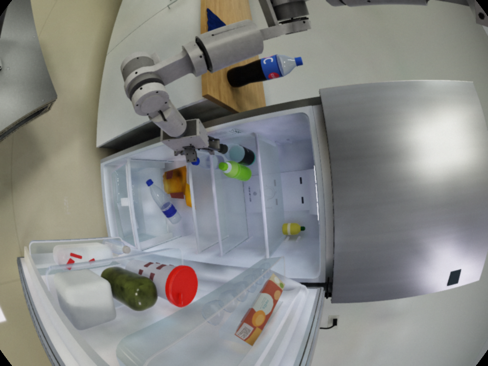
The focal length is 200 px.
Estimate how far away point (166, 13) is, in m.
0.687
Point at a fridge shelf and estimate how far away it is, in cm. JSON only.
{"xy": [267, 145], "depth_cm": 81.0}
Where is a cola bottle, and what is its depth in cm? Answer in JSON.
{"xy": [240, 76], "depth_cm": 66.1}
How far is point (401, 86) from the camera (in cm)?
35.3
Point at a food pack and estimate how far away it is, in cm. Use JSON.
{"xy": [258, 307], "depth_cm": 33.1}
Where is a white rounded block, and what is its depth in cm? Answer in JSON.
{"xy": [86, 307], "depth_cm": 24.5}
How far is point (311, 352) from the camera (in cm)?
22.7
